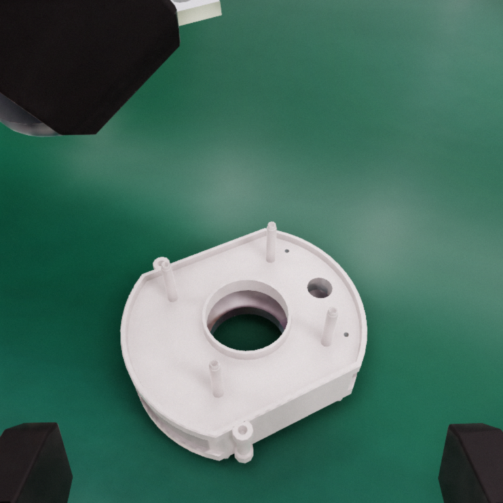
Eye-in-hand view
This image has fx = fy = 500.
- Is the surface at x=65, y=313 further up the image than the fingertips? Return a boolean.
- True.
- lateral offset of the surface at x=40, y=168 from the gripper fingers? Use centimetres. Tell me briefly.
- 9.9 centimeters to the left or so.
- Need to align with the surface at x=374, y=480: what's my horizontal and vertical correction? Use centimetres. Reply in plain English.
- 3.5 centimeters to the right and 4.9 centimeters down, then it's aligned.
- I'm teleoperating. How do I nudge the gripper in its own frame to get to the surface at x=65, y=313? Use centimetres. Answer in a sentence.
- In the end effector's own frame, reaching the surface at x=65, y=313 takes a move of 6.8 centimeters to the left, 2.6 centimeters down and 8.6 centimeters forward.
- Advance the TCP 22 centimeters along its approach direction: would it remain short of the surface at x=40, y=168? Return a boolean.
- False
